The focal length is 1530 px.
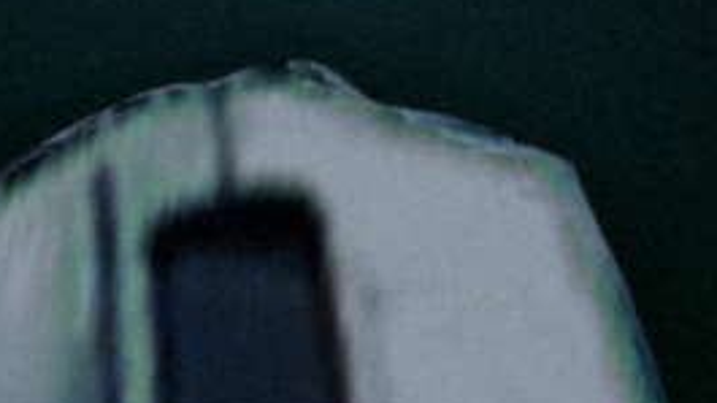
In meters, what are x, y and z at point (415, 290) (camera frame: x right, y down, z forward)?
(0.004, 0.007, 0.120)

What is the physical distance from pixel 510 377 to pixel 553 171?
2.0cm

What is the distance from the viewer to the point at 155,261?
0.120m

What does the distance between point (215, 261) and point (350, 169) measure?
0.047ft

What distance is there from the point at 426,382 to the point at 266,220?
0.019 m

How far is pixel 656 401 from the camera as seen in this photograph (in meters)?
0.119

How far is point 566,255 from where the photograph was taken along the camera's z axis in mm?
123

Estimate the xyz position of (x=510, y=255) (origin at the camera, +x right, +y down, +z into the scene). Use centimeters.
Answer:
(1.2, 0.4, 12.2)

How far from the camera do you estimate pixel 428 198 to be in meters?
0.125

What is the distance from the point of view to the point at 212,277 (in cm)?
11.9

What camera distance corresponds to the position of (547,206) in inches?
4.92

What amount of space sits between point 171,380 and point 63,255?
1.5 cm

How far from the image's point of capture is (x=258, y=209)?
12.2cm

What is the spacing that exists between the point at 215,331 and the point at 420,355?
0.052 feet

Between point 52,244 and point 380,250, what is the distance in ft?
0.086

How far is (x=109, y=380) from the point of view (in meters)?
0.114

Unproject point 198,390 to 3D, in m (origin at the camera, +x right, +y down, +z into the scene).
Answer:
(-0.012, 0.014, 0.113)

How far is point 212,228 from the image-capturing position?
12.1 cm
